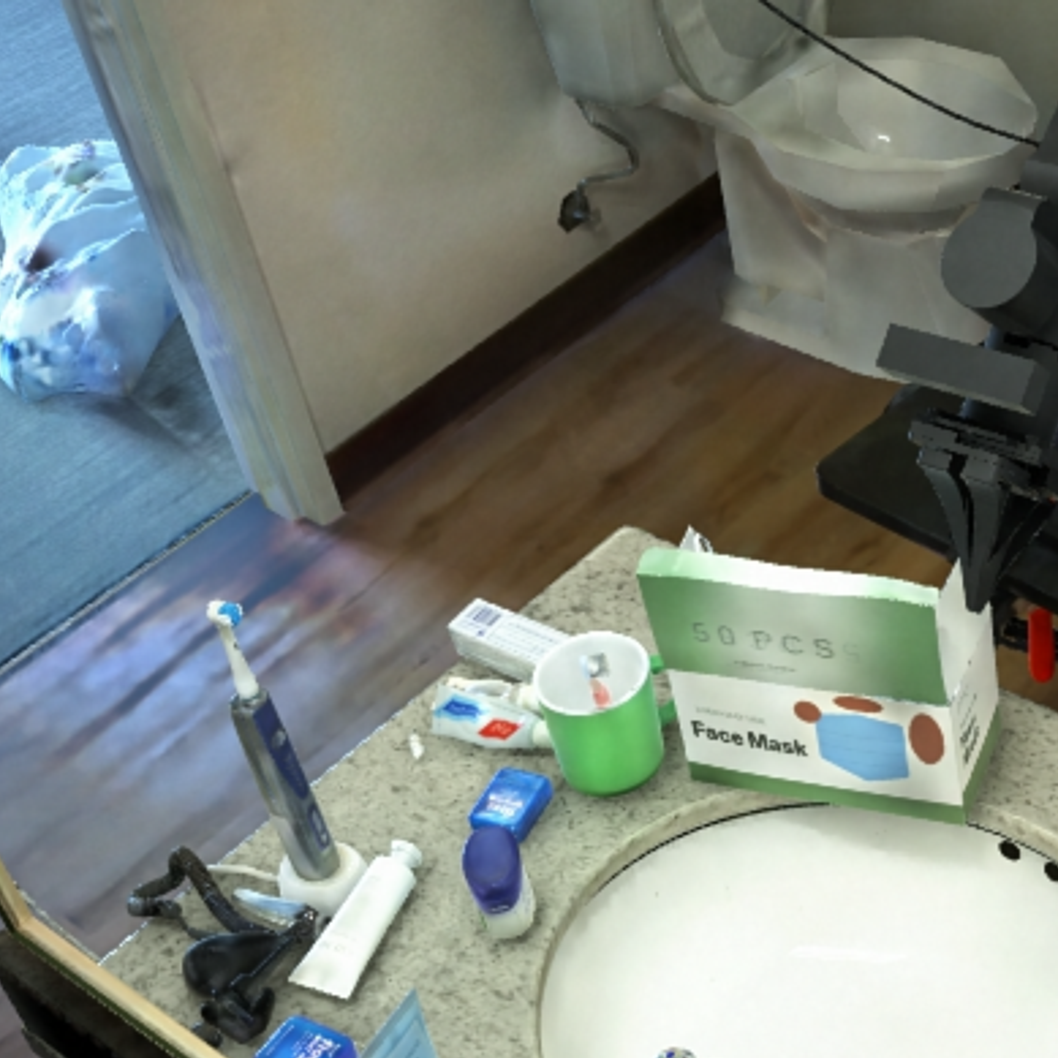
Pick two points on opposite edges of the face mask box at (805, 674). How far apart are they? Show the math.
Actual size ≈ 21.8 cm
Endpoints: (661, 658), (997, 696)
Apparent size = √((997 − 661)² + (696 − 658)²) = 338 px
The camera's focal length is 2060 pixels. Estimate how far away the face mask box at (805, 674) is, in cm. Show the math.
Distance = focal length × actual size / apparent size = 2060 × 21.8 / 338 = 132.9 cm
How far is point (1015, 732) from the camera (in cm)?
136.8
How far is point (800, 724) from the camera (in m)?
1.29
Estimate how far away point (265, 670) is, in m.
2.83
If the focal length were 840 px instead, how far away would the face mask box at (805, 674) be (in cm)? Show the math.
Distance = focal length × actual size / apparent size = 840 × 21.8 / 338 = 54.2 cm
